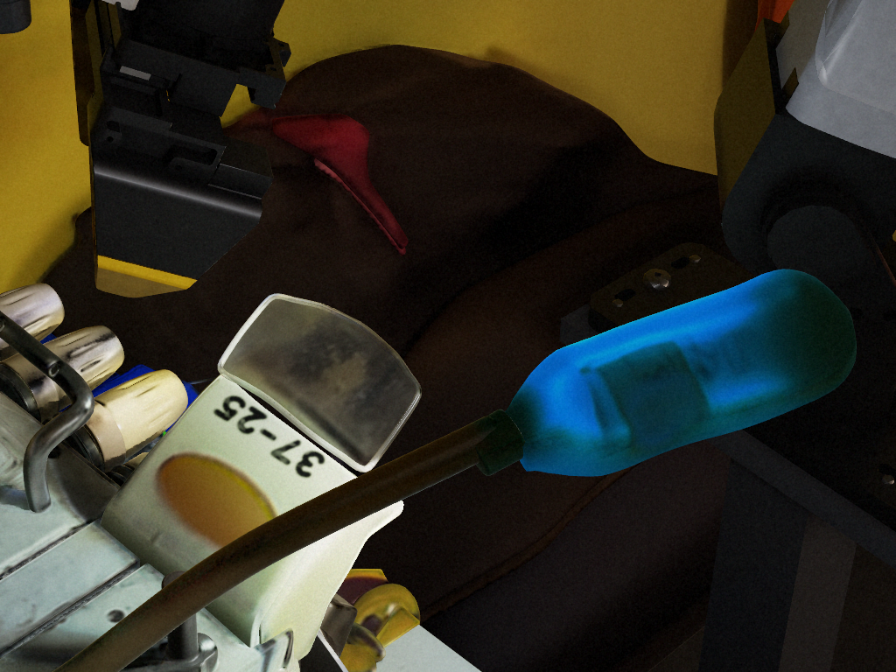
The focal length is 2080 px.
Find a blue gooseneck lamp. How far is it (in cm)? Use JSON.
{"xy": [593, 384], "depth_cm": 40.9}
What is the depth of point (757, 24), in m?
1.546
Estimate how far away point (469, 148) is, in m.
1.162
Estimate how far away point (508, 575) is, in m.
1.066
